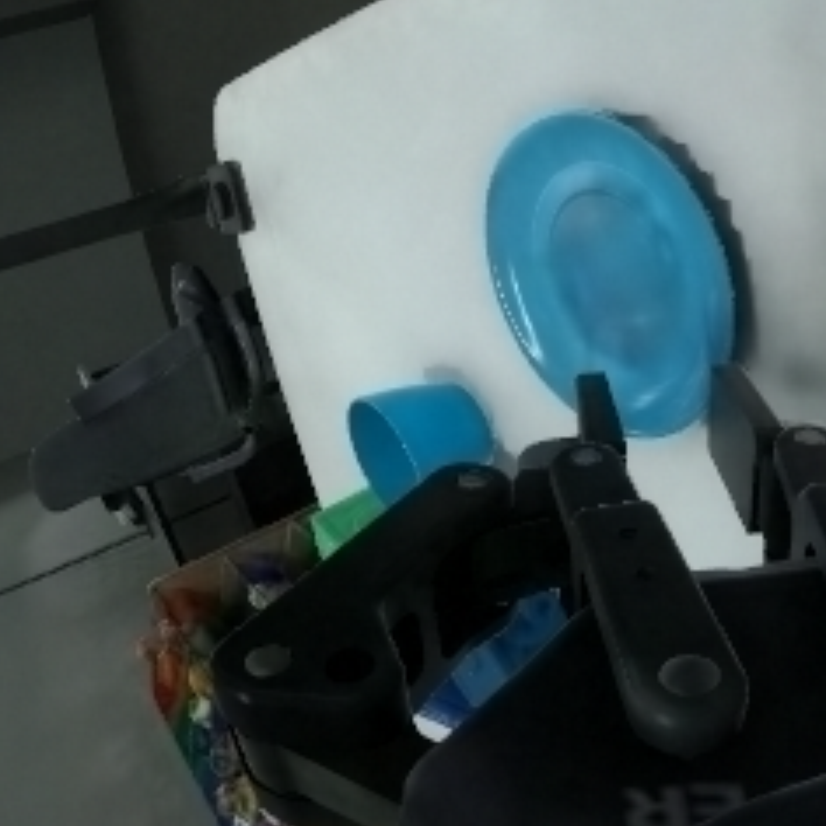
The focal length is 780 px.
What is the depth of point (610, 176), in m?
0.21
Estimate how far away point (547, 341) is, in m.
0.25
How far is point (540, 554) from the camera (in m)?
0.12
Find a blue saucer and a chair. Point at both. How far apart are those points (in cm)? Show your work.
Blue saucer: pixel (607, 211), depth ≈ 21.5 cm
Chair: pixel (127, 407), depth ≈ 160.9 cm
Gap in the image plane ≈ 94.9 cm
Depth gap = 160.9 - 21.5 = 139.4 cm
Distance = √(gap in the image plane² + depth gap²) = √(94.9² + 139.4²) = 168.6 cm
